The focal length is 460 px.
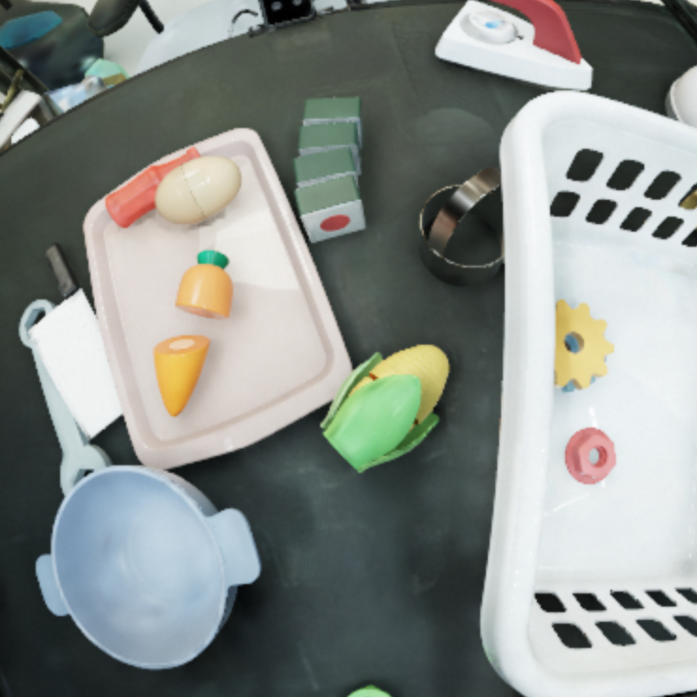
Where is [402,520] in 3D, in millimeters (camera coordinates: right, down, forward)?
(32, 100, 252)

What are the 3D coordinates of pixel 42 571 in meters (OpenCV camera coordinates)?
(-0.193, 0.127, 0.213)

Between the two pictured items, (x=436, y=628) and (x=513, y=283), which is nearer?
(x=513, y=283)

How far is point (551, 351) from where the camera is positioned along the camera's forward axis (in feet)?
0.497

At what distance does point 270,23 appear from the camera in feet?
1.105

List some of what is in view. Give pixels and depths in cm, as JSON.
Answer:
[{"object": "red toy", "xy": [584, 470], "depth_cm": 22.9}, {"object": "blue toy pot", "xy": [153, 598], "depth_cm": 25.0}, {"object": "white basket", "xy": [675, 447], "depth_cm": 23.8}]

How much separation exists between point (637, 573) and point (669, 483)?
63 millimetres

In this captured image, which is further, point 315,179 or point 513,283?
point 315,179

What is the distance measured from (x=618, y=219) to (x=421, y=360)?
158 millimetres

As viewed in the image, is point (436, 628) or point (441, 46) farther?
point (441, 46)

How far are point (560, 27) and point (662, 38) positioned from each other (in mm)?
197

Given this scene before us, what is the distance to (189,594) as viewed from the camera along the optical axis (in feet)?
0.818

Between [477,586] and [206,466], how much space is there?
0.185m

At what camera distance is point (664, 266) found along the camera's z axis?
0.265m

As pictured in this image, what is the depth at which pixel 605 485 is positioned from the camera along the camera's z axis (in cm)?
23.8

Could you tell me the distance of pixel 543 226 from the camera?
161 millimetres

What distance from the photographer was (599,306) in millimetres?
262

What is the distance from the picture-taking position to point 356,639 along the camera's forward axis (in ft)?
0.780
